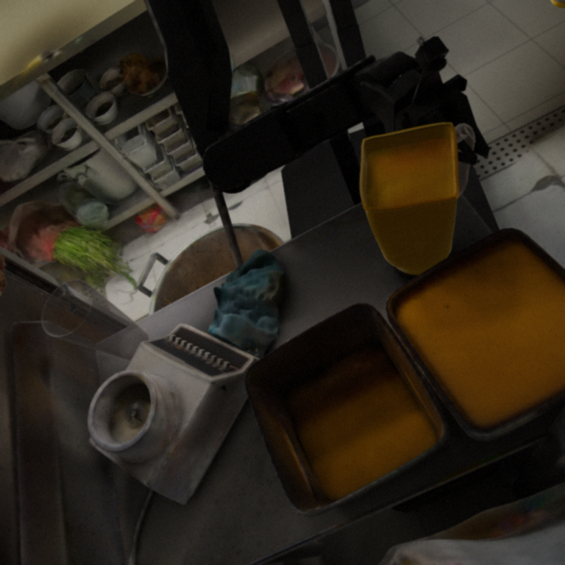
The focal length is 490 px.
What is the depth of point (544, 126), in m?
1.755
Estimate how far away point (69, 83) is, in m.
1.826
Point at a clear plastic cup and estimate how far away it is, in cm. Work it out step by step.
Position in the image: (65, 321)
Edges: (78, 344), (111, 303)
Size in the image = sqrt((111 - 78)^2 + (344 - 303)^2) = 53 px
Actual size ≈ 7.7 cm
Distance from the camera = focal length * actual size / size in the image = 490 * 7.7 / 53 = 71.2 cm
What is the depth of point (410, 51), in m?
2.139
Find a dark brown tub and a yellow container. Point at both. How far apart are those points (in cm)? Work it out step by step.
Dark brown tub: at (465, 327), depth ≈ 56.1 cm
Yellow container: at (418, 192), depth ≈ 55.7 cm
Difference across the image ≈ 16.4 cm
Depth difference = 56.1 - 55.7 = 0.4 cm
Total distance = sqrt(difference across the image^2 + depth difference^2) = sqrt(16.4^2 + 0.4^2) = 16.4 cm
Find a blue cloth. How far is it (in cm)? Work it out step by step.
Position in the image: (256, 292)
Edges: (216, 298), (278, 306)
Size in the image = sqrt((278 - 216)^2 + (306 - 298)^2) = 63 px
Actual size ≈ 10.0 cm
Distance from the camera = focal length * actual size / size in the image = 490 * 10.0 / 63 = 77.8 cm
